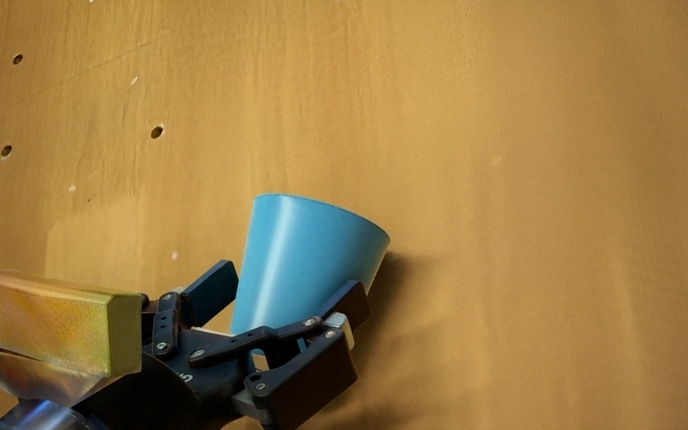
**Question:** ok so the point at (99, 42) and the point at (449, 72), which one is further away from the camera in this shot
**Answer:** The point at (99, 42)

**Question:** ok so the point at (251, 175) and the point at (668, 203), which one is further away from the camera in this shot
**Answer:** The point at (251, 175)

**Question:** ok so the point at (39, 245) and the point at (403, 354), which one is further away from the camera in this shot
**Answer:** The point at (39, 245)

**Question:** How far back from the lens is the point at (253, 157)?
**Answer:** 1.106 meters

